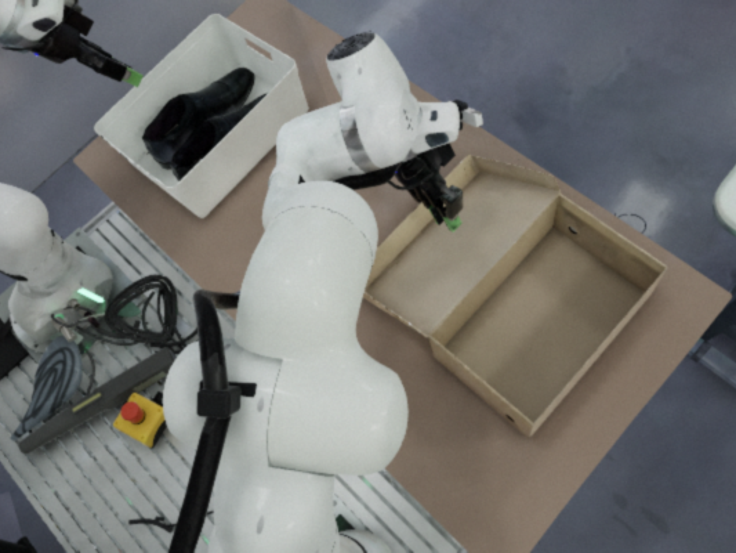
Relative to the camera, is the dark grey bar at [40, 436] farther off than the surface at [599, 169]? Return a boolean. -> false
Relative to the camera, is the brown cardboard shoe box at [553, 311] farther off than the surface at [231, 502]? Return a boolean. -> true
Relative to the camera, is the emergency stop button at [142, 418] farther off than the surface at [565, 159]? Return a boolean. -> false
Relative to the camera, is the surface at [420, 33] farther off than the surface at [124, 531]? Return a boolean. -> true
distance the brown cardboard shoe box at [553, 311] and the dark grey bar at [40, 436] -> 0.98 metres
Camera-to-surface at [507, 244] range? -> 1.09 metres
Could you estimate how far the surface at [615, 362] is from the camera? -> 1.10 metres
